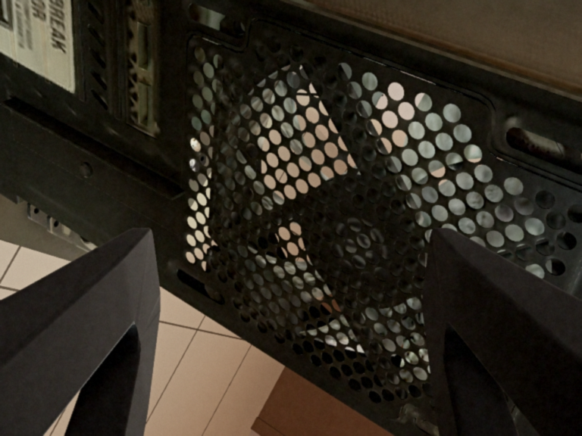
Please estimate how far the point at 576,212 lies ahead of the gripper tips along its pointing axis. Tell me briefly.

Looking down the gripper's axis, the fingertips are behind the point at 576,212 by 0.058 m.

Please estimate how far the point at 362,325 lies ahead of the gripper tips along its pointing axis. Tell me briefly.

Looking down the gripper's axis, the fingertips are behind the point at 362,325 by 0.084 m.

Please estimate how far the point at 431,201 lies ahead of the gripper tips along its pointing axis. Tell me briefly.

Looking down the gripper's axis, the fingertips are behind the point at 431,201 by 0.093 m.

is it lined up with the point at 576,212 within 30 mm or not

No.

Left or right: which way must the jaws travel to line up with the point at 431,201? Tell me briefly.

Compared with the jaws, the point at 431,201 is off to the right.

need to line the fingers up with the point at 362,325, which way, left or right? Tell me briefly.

From the hand's current position, the point at 362,325 is to the right.

